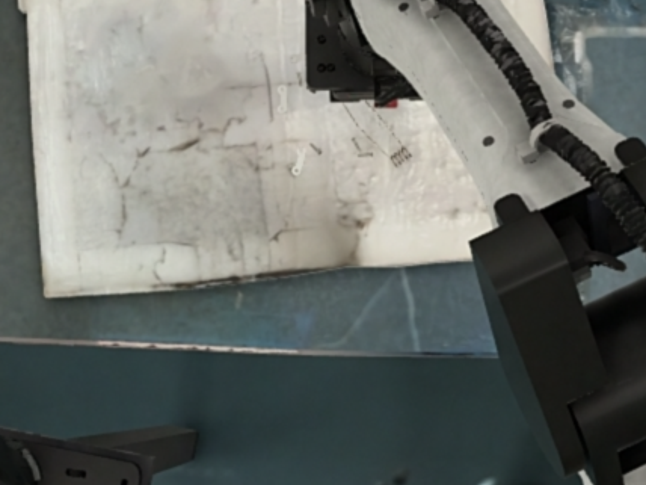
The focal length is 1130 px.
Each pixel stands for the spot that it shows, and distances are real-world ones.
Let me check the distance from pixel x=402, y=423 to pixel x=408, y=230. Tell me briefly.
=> approx 781 mm
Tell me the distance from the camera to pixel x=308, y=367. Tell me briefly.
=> 1576 mm.
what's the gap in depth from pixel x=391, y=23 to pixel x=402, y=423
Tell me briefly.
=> By about 1041 mm.
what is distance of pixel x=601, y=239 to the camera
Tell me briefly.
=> Roughly 452 mm.
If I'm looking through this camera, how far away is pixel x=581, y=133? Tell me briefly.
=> Close to 445 mm.
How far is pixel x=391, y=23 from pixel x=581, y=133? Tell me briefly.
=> Just about 117 mm.
